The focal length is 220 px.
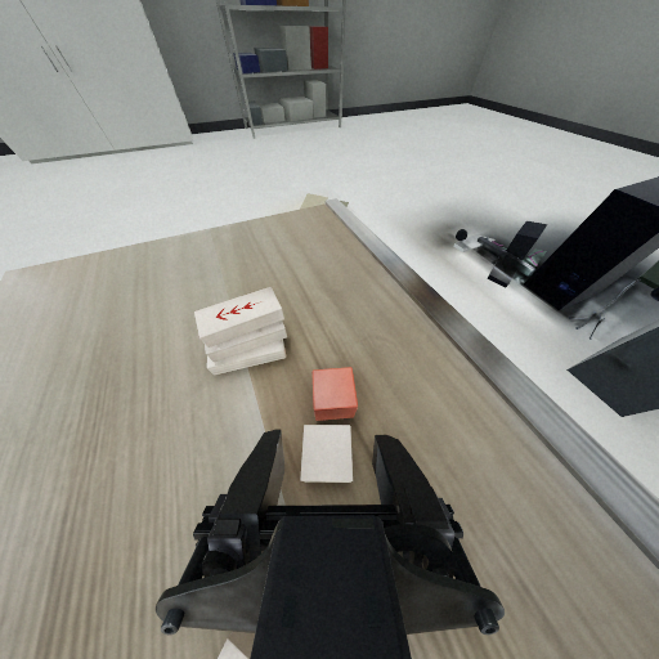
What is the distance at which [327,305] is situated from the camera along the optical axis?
0.758ft

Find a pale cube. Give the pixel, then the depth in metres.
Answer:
(321, 456), 0.127 metres

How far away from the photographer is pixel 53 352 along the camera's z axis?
0.197m

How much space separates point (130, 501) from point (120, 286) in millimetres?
217

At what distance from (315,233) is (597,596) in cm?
36.8

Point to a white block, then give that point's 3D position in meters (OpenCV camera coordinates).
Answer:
(234, 322), at (-0.070, -0.005, 0.164)

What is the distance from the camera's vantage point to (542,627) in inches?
4.32

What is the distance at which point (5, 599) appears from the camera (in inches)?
4.48

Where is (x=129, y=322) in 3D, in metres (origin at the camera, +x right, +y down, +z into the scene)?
(-0.195, -0.007, 0.217)

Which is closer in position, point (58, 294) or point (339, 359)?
point (339, 359)

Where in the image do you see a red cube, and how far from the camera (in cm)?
(335, 397), 14.7 cm

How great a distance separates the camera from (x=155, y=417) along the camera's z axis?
0.166 m

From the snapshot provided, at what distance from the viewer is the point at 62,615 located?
0.364 feet

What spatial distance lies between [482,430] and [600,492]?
2.63 inches

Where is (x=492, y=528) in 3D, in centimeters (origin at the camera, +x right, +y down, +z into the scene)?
(9.6, 11.7, 13.1)

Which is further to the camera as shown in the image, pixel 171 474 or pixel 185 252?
pixel 185 252

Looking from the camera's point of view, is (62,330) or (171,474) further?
(62,330)

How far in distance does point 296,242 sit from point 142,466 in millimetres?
266

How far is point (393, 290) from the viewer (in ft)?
0.802

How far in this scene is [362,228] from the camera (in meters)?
0.306
